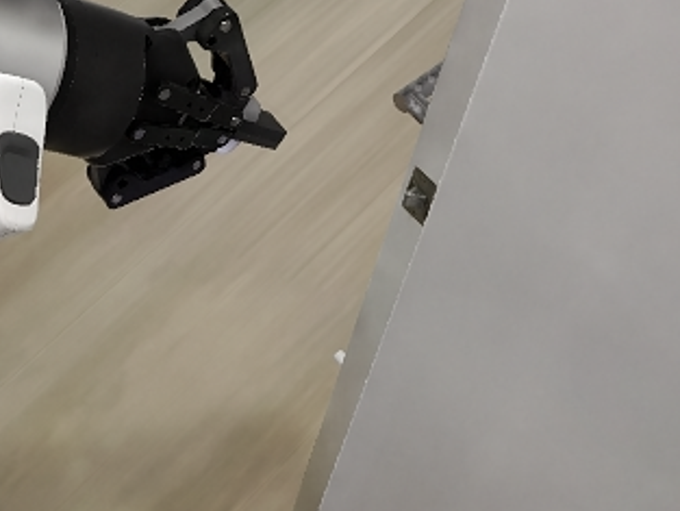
Q: Tell me the distance between the camera and the spot at column 609, row 127. (Unit: m)
A: I'd estimate 0.60 m.
Q: Which object, the spot at column 64, row 388 or the spot at column 348, row 483, has more distance to the camera?
A: The spot at column 64, row 388, by depth.
Q: Depth check: which is nearer the camera, the spot at column 294, row 388 or the spot at column 266, row 9?
A: Going with the spot at column 294, row 388.
Q: Need the farther of the spot at column 279, row 111 and the spot at column 287, row 481 from the camera.
A: The spot at column 279, row 111 is deeper.
Q: Next, the distance between the spot at column 294, row 388 and the spot at column 279, row 111. (Unit: m)
A: 0.49 m or so.
